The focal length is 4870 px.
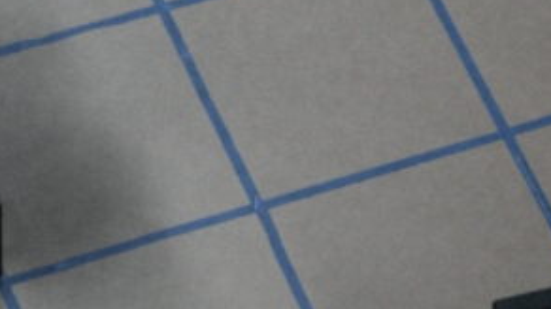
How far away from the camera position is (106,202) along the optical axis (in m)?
4.299

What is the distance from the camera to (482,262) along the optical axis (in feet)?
14.028

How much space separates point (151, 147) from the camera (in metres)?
4.338

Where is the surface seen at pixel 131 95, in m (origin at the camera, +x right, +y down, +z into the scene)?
(-0.130, -0.053, 4.373)

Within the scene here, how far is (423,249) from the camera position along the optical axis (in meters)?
4.282

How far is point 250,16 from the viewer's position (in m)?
4.433

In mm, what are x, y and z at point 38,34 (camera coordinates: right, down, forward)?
(-215, -109, 4410)

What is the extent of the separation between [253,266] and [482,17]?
1.159 feet

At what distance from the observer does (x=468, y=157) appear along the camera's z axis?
14.256ft

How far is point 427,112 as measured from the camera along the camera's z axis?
4374 millimetres

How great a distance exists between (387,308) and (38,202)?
32.5cm

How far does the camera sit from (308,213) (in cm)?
430.0

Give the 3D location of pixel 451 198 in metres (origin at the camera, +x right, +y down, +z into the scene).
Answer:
(0.156, 0.039, 4.317)

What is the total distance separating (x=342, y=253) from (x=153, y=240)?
16.6cm

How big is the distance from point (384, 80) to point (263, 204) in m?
0.180

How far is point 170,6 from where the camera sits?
4436mm
